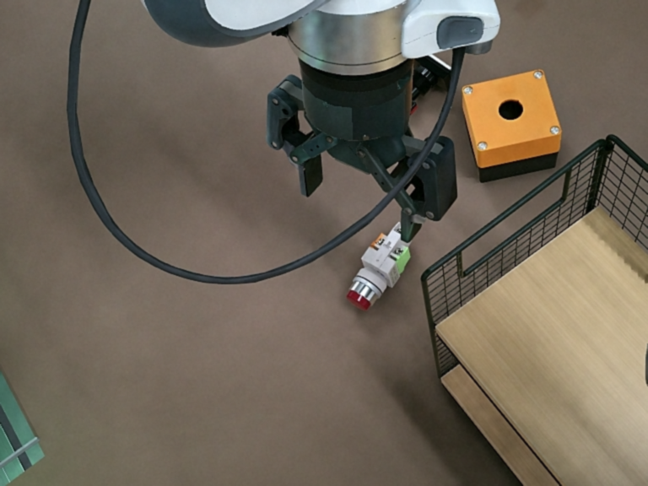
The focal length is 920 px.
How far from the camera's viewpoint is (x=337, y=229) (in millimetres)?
888

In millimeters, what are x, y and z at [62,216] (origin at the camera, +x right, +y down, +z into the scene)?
(-268, -27, 947)

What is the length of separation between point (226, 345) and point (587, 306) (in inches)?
13.79

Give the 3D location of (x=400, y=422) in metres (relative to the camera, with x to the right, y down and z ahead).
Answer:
(0.066, 0.156, 0.803)

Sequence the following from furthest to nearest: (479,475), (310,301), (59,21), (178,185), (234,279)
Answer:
(59,21) → (178,185) → (310,301) → (479,475) → (234,279)

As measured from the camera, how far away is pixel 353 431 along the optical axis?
2.645ft

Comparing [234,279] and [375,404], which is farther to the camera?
[375,404]

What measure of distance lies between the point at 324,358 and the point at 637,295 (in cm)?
29.8

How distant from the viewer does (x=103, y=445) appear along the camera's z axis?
2.756 ft

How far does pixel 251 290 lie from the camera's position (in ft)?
2.879

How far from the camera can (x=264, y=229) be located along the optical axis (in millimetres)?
901

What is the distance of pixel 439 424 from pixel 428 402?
0.070ft

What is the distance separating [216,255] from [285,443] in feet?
0.653

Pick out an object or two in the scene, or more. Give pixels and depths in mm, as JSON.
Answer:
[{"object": "push button", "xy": [375, 259], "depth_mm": 825}, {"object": "black wire shelf", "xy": [530, 394], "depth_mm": 632}]

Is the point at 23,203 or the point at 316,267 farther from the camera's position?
the point at 23,203

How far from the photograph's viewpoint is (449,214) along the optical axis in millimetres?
874

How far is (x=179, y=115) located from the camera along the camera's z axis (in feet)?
3.194

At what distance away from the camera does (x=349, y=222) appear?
2.916ft
